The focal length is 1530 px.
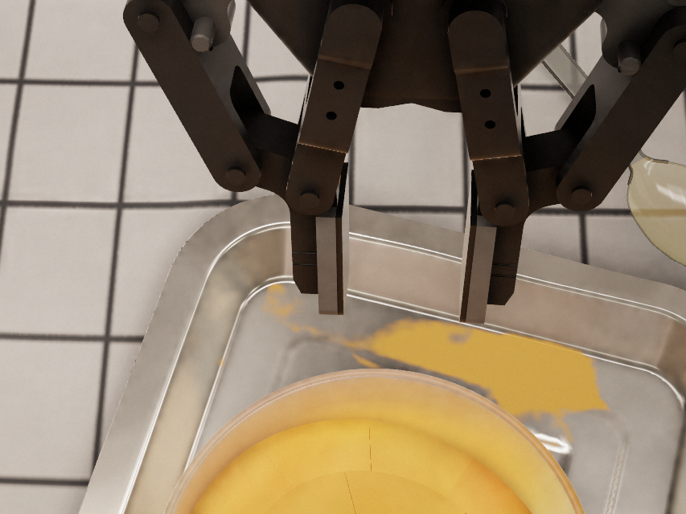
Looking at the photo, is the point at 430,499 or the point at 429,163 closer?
the point at 430,499

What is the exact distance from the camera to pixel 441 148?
51.6cm

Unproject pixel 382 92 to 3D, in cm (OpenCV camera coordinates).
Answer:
(0.9, -3.8, 35.7)

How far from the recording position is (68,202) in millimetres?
510

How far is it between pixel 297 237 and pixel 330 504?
7.7 centimetres

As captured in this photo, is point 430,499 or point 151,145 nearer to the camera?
point 430,499

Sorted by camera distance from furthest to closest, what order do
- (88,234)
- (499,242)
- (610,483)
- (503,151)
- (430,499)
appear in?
(88,234), (610,483), (430,499), (499,242), (503,151)

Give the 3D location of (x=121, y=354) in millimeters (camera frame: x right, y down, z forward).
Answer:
(-70, 31, 487)

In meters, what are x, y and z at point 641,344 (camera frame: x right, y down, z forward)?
(0.093, 0.027, 0.476)

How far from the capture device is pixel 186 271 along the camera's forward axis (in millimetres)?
480

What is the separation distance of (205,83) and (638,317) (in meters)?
0.179

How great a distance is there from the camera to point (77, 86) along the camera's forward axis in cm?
52.9

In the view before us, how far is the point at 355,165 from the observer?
0.514m

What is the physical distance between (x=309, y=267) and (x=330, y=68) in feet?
0.238

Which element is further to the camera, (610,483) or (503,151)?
(610,483)

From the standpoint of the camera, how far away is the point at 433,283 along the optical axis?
484 millimetres

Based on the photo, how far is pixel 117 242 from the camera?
19.81 inches

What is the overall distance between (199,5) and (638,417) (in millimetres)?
203

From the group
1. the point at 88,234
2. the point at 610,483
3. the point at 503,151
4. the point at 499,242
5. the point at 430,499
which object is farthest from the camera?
the point at 88,234

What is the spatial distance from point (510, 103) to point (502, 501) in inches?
5.11

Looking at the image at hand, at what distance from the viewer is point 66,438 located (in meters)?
0.475

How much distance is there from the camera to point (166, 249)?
0.502 m
